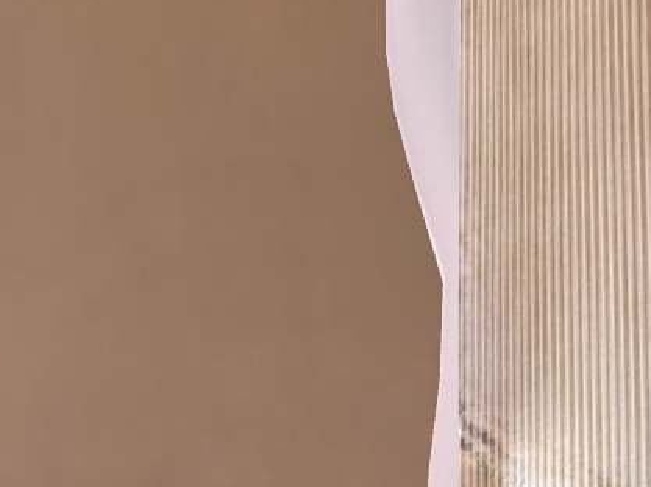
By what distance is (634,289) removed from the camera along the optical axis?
63.5cm

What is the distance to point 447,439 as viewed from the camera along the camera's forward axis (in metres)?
0.810

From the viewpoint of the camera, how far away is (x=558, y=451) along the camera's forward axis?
68.0cm

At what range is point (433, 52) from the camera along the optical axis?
847 mm

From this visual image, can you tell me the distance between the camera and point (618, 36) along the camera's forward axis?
0.671m

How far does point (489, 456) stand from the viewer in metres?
0.743

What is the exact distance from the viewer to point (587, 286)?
26.46 inches

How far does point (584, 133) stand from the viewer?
0.690m
